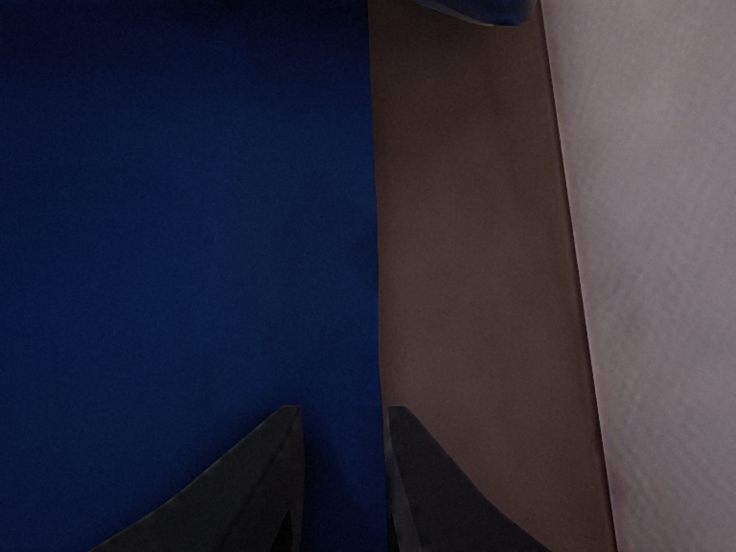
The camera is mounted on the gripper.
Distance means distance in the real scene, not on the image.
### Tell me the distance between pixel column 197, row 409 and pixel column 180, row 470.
0.8cm

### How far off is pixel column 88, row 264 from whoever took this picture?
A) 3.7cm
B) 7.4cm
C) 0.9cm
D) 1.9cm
B

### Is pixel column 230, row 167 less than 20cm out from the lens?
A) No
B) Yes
B

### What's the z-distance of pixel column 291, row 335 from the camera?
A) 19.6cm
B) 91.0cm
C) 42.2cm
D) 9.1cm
D

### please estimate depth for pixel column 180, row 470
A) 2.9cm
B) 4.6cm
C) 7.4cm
C

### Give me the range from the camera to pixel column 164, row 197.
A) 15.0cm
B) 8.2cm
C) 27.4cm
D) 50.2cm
B

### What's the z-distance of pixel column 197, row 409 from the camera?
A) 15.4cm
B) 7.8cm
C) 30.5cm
B

